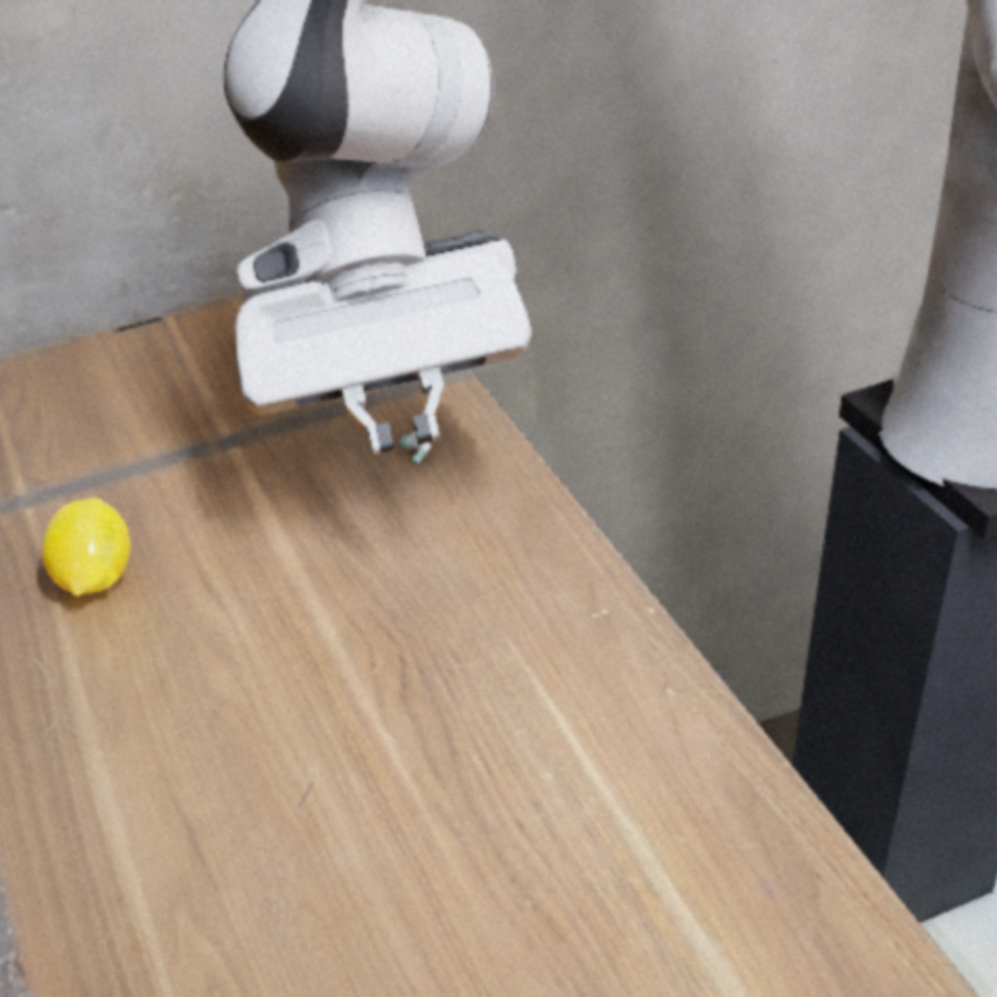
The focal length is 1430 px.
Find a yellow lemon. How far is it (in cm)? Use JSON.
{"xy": [102, 553], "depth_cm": 101.8}
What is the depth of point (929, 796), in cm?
122.2
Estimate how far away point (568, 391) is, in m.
1.579
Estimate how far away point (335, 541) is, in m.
1.074
